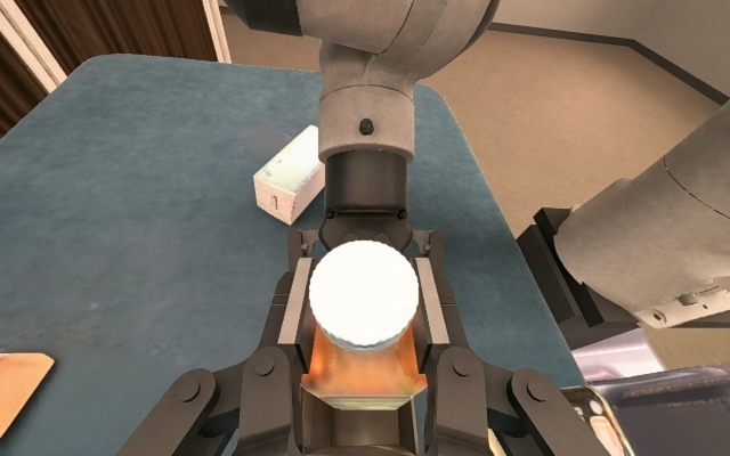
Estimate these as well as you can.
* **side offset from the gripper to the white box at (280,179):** left by 10.2 cm
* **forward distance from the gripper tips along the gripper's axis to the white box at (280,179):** 22.3 cm
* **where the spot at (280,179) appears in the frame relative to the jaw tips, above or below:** above
